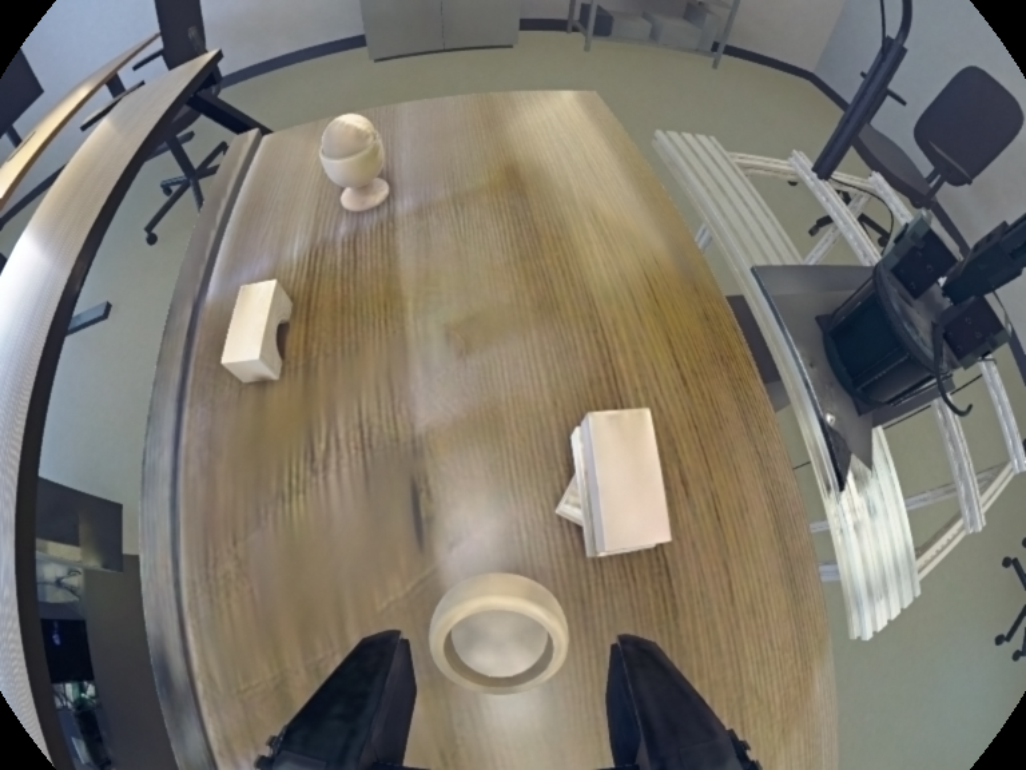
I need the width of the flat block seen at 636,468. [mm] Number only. 31
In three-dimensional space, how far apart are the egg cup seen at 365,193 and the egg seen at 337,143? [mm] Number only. 58
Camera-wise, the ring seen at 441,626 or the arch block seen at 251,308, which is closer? ring
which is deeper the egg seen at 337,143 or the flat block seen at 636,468 egg
